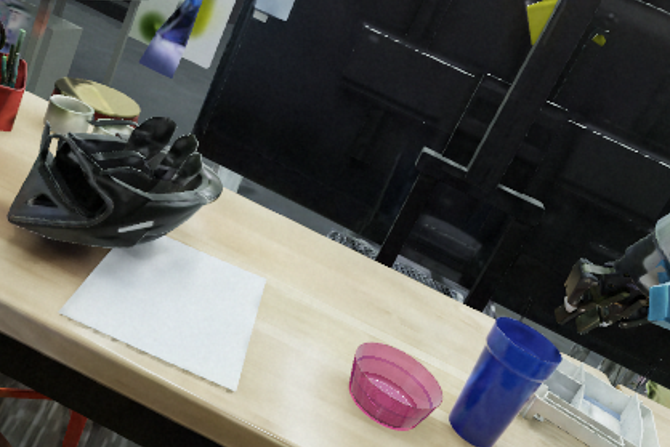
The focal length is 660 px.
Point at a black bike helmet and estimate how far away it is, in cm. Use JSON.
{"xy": [125, 177], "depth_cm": 96.3}
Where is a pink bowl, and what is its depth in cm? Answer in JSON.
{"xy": [407, 385], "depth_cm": 86.6}
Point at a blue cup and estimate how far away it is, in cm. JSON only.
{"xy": [516, 354], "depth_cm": 78.1}
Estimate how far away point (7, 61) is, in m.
1.07
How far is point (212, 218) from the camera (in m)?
1.13
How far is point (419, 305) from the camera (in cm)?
115.6
